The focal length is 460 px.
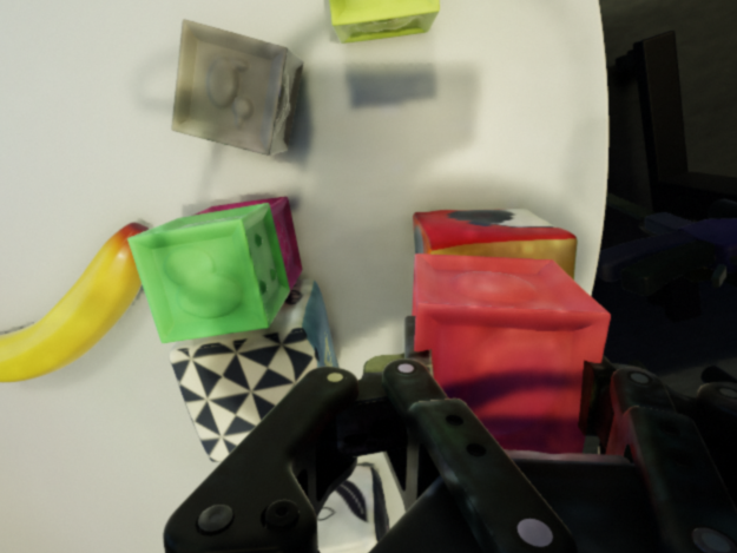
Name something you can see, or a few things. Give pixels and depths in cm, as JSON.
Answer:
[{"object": "grey block", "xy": [254, 87], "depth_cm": 23.9}, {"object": "banana", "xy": [65, 324], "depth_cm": 29.7}, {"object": "green block", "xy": [225, 293], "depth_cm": 21.5}]

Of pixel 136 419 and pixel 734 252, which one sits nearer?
pixel 734 252

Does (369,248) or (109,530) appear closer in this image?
(369,248)

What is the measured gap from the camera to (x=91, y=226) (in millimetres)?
316

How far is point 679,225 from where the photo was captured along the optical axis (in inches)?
15.46

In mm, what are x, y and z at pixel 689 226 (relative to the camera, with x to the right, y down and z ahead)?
(262, -40, 372)

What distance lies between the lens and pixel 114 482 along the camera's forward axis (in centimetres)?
38.3

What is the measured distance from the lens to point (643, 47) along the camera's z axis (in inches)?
32.53

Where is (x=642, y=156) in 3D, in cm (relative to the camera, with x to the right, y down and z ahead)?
(60.0, -26.4, 100.1)

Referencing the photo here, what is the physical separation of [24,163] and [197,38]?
0.165 meters

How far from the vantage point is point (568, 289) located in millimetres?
146

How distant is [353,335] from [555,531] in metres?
0.274

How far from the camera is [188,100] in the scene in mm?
241

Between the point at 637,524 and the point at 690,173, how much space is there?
100.7 centimetres

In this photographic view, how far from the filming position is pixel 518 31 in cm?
27.3

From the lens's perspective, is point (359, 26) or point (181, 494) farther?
point (181, 494)

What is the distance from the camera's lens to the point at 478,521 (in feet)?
0.228

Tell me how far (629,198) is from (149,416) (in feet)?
3.453
